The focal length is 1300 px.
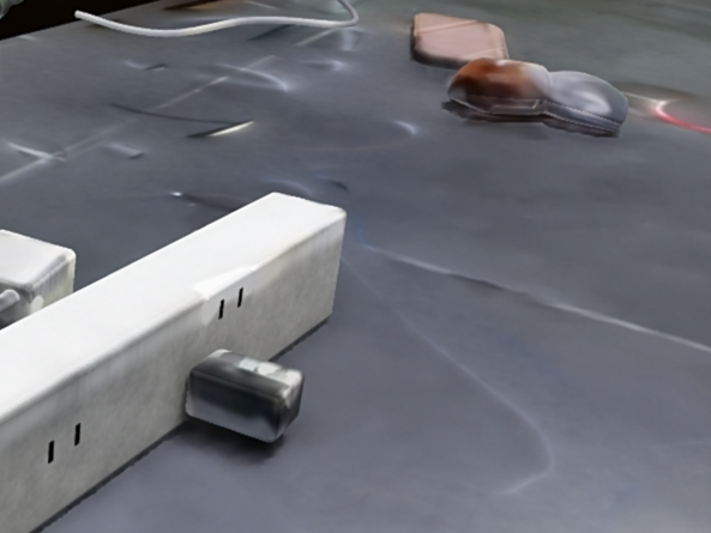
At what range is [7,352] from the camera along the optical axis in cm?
39.2

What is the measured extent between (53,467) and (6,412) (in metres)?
0.036

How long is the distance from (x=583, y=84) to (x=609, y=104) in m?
0.022

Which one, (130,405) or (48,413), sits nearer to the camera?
(48,413)

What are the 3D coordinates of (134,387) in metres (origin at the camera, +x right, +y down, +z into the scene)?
(-0.072, 0.039, 0.423)

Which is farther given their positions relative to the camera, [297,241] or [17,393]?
[297,241]

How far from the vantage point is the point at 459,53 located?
3.174 ft

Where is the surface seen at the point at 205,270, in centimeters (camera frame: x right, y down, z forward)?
(-5.3, 0.1, 46.5)

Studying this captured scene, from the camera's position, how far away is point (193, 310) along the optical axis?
44.3 cm

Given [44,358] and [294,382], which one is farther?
[294,382]

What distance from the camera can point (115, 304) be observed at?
0.430 meters

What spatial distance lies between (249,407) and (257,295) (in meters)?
0.054

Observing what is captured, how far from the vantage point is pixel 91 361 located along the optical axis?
0.396 m

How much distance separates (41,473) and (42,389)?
0.029 meters

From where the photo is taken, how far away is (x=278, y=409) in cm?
44.5

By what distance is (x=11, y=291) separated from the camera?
1.614 feet

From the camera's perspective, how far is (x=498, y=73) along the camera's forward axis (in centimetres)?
85.0
